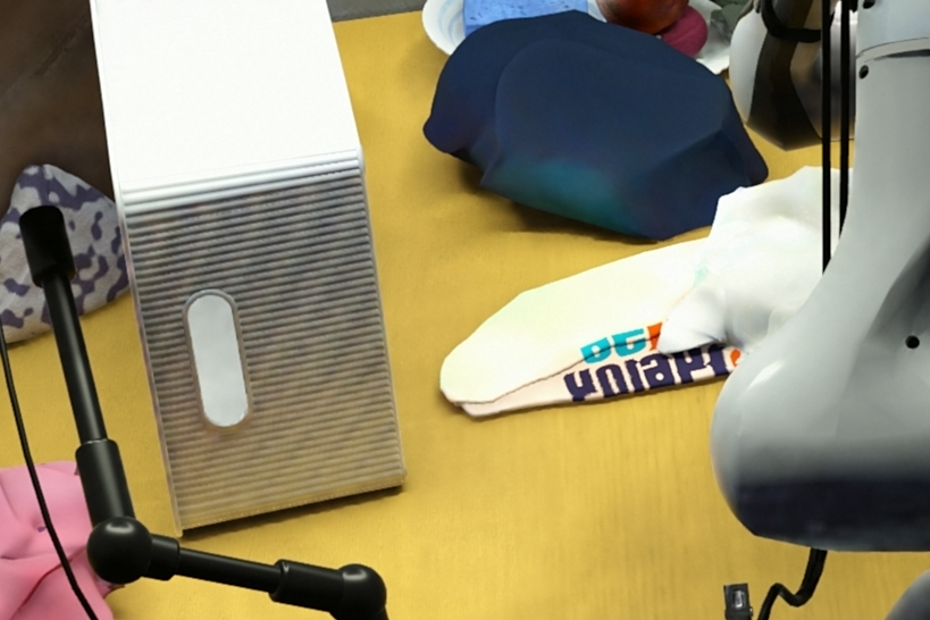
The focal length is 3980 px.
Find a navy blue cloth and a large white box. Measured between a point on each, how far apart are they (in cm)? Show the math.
Navy blue cloth: at (608, 155), depth: about 293.6 cm
Large white box: at (299, 402), depth: about 267.3 cm
Gap across the image: about 29.1 cm
Depth gap = 293.6 - 267.3 = 26.3 cm
Straight-line distance = sqrt(gap across the image^2 + depth gap^2) = sqrt(29.1^2 + 26.3^2) = 39.2 cm
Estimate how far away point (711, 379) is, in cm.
278.5
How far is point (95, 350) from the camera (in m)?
2.942
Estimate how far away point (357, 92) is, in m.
3.197
